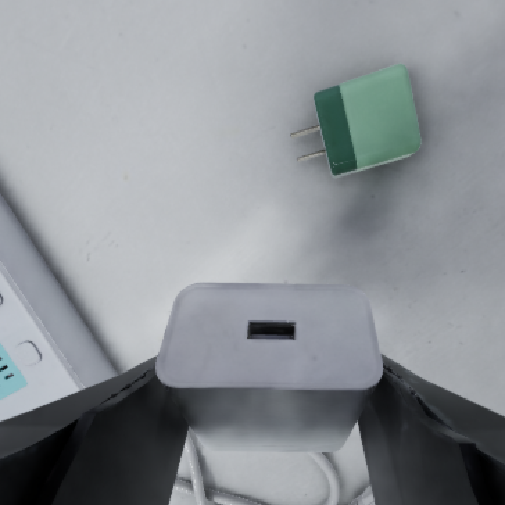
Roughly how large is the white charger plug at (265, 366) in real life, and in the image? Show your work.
Actual size ≈ 5.4 cm
Opposite edges: (155, 365), (382, 369)
Size in the image = √((382 − 155)² + (369 − 365)²) = 227 px
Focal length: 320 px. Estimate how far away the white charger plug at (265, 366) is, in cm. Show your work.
Depth = focal length × actual size / size in the image = 320 × 5.4 / 227 = 7.6 cm
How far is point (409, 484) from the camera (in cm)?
6.3
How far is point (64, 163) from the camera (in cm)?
20.8
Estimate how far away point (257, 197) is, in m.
0.20
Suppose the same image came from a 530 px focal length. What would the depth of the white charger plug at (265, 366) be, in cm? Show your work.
Depth = focal length × actual size / size in the image = 530 × 5.4 / 227 = 12.6 cm
